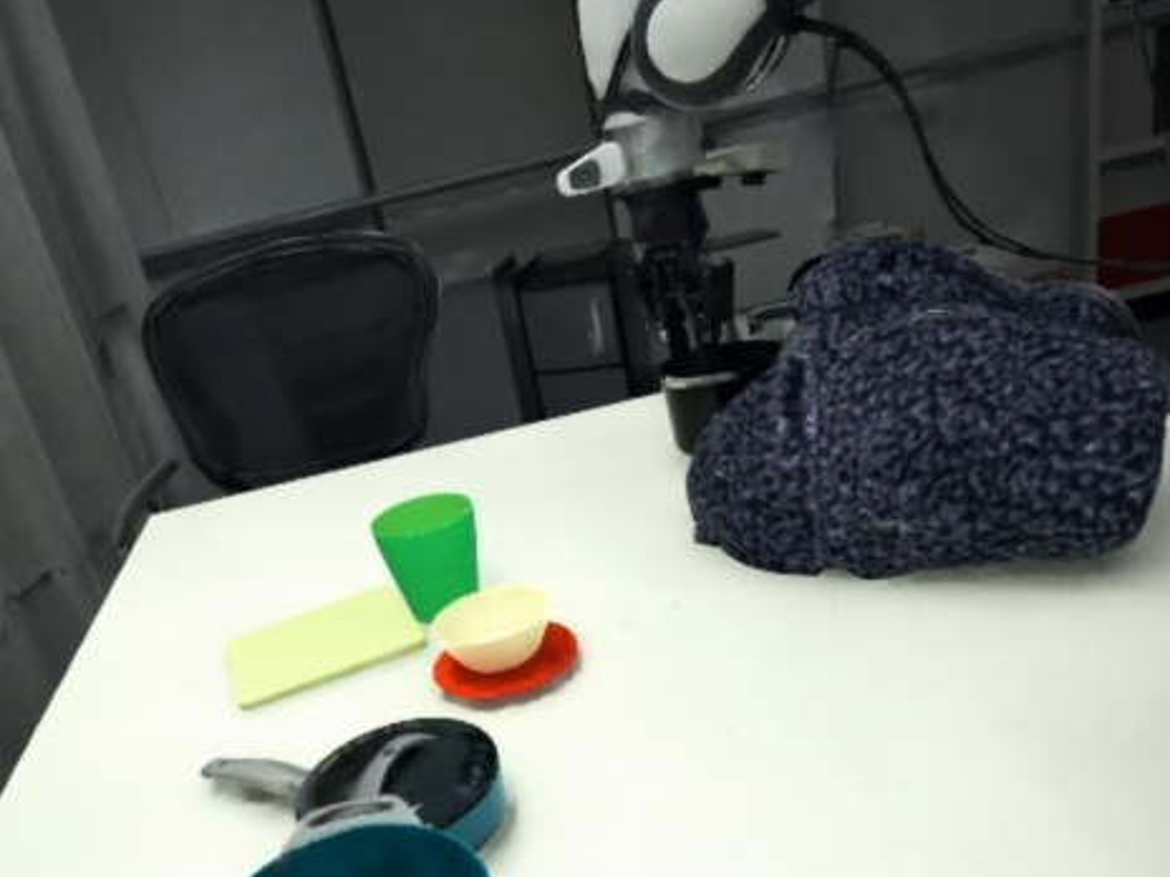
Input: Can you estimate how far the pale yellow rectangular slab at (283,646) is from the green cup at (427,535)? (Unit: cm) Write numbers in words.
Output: fifteen centimetres
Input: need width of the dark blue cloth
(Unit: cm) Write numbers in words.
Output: twenty-seven centimetres
